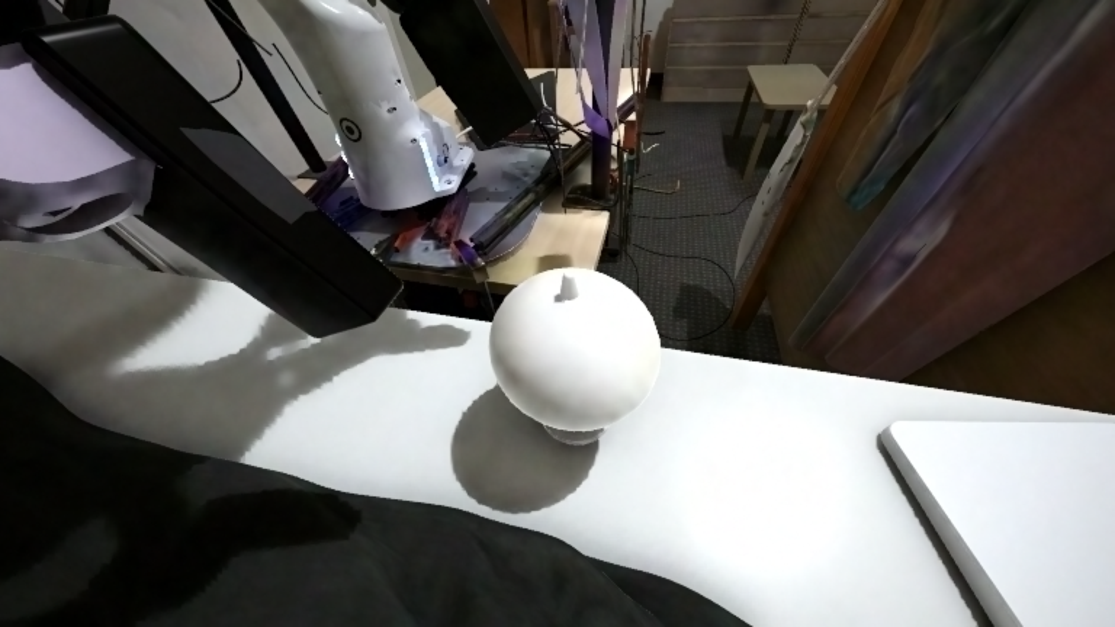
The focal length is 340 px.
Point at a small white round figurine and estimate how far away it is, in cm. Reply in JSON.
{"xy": [584, 362], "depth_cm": 7.6}
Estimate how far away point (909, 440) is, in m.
0.107
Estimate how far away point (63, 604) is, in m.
0.086
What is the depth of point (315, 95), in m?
1.162
